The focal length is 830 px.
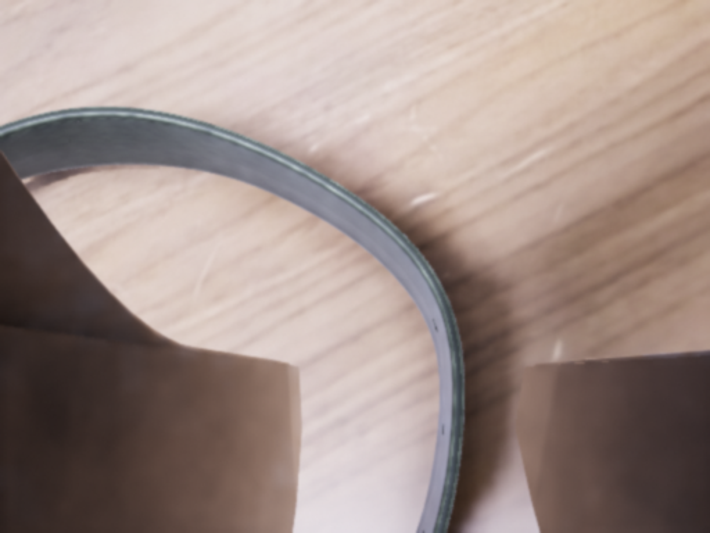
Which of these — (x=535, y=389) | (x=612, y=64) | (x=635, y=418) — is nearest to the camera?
(x=635, y=418)

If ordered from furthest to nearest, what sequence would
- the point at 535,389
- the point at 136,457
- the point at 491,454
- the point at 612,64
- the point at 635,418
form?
1. the point at 612,64
2. the point at 491,454
3. the point at 535,389
4. the point at 635,418
5. the point at 136,457

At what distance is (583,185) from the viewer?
8.79 inches

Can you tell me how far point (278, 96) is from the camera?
0.240 meters

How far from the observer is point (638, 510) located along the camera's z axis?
0.070 meters

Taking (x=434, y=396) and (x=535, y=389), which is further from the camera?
(x=434, y=396)

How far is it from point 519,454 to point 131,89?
0.151 meters

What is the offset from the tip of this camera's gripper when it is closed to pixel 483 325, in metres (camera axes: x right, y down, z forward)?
(0.026, -0.002, 0.103)

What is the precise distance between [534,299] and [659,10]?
91 millimetres

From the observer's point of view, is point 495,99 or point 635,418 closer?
point 635,418

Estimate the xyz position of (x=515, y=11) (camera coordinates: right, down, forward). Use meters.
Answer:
(0.046, -0.073, 0.238)

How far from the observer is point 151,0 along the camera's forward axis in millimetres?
252

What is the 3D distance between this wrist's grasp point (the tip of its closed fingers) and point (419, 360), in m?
0.103

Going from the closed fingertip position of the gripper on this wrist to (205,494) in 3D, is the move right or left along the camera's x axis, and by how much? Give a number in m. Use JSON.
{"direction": "left", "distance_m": 0.017}

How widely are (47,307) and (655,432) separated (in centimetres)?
5.1

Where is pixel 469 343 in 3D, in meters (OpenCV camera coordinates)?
(0.030, 0.020, 0.216)

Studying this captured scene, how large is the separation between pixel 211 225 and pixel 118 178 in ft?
0.105

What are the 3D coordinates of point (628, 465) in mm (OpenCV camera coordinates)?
(24, 17, 72)

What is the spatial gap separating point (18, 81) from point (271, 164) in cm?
10.0

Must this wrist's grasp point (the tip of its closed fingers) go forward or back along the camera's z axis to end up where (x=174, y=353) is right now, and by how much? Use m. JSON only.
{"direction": "back", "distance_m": 0.069}

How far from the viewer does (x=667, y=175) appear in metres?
0.221

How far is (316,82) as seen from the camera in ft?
0.785

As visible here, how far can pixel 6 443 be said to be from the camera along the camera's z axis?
2.5 cm

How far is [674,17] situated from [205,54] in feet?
0.443

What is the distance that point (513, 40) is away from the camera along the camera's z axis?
236 millimetres

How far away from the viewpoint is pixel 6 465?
25 millimetres
